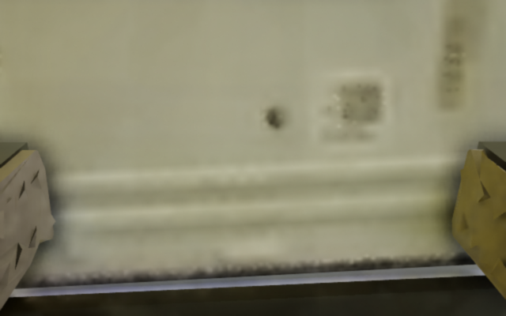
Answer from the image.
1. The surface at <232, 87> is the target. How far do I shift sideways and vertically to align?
0.003 m to the left; 0.014 m up.
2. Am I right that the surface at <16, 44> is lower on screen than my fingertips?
No.
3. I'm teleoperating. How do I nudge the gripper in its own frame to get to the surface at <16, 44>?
0.039 m to the left; 0.020 m up; 0.014 m forward.
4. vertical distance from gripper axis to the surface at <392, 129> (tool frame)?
0.007 m up.
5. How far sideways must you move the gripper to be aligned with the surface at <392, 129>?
0.023 m to the right.
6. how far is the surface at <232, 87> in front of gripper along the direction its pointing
0.011 m.
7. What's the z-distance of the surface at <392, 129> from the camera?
0.077 m.
